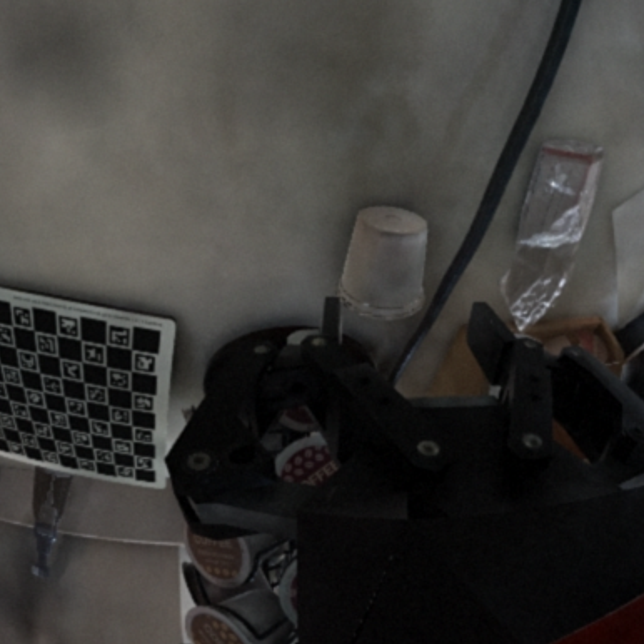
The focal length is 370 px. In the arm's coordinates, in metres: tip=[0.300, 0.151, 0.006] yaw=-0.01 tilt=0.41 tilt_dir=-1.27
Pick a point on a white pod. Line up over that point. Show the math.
White pod: at (391, 292)
Spot straight below the gripper: (395, 291)
Offset right in the image ≈ -0.003 m
Offset up in the image ≈ 0.000 m
Image right, in the arm's axes = (cos(yaw), sin(yaw)) = (cos(-0.01), sin(-0.01)) = (1.000, -0.010)
Image up, in the arm's axes = (-sin(yaw), cos(yaw)) = (0.010, 1.000)
Move = offset right × image right + offset up × image up = -0.003 × (1.000, -0.010) + 0.000 × (0.010, 1.000) = (-0.003, 0.000) m
Target = tip + move = (0.300, 0.151) + (-0.003, 0.000) = (0.297, 0.151) m
Distance to move = √((-0.003)² + 0.000²) = 0.003 m
Lined up before the move (within 0.02 m)? 0.003 < 0.02, so yes
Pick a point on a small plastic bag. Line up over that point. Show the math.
Small plastic bag: at (571, 169)
Spot straight below the gripper: (395, 291)
Offset right in the image ≈ 0.106 m
Offset up in the image ≈ 0.060 m
Image right, in the arm's axes = (cos(yaw), sin(yaw)) = (cos(-0.01), sin(-0.01)) = (1.000, -0.010)
Image up, in the arm's axes = (-sin(yaw), cos(yaw)) = (0.010, 1.000)
Move = offset right × image right + offset up × image up = 0.106 × (1.000, -0.010) + 0.060 × (0.010, 1.000) = (0.107, 0.059) m
Target = tip + move = (0.300, 0.151) + (0.107, 0.059) = (0.407, 0.210) m
Distance to move = √(0.107² + 0.059²) = 0.122 m
Lined up before the move (within 0.02 m)? 0.122 ≥ 0.02, so no
